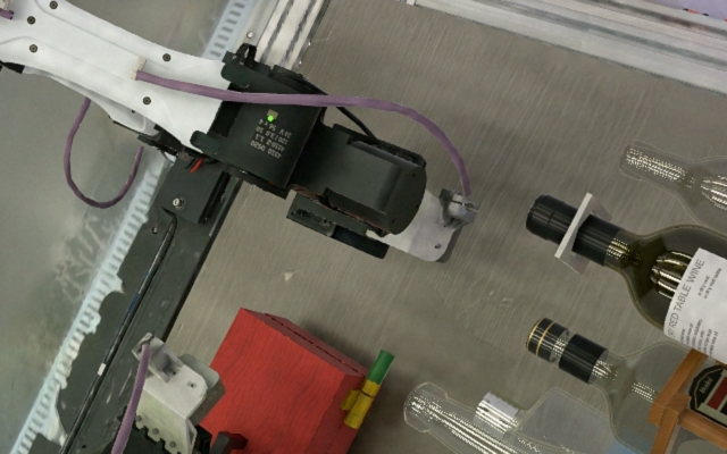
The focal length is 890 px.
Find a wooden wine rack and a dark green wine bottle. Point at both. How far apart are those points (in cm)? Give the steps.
Wooden wine rack: at (670, 400), depth ≈ 55.0 cm
Dark green wine bottle: at (679, 293), depth ≈ 54.4 cm
Difference in the image plane ≈ 6.7 cm
Depth difference = 55.0 − 54.4 = 0.6 cm
Straight-line distance = √(difference in the image plane² + depth difference²) = √(6.7² + 0.6²) = 6.7 cm
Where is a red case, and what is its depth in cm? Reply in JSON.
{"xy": [372, 389], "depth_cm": 82.3}
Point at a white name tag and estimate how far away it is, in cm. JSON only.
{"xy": [583, 212], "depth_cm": 59.4}
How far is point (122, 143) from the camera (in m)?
1.120
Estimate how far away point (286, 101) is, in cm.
59.8
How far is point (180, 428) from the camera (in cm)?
67.8
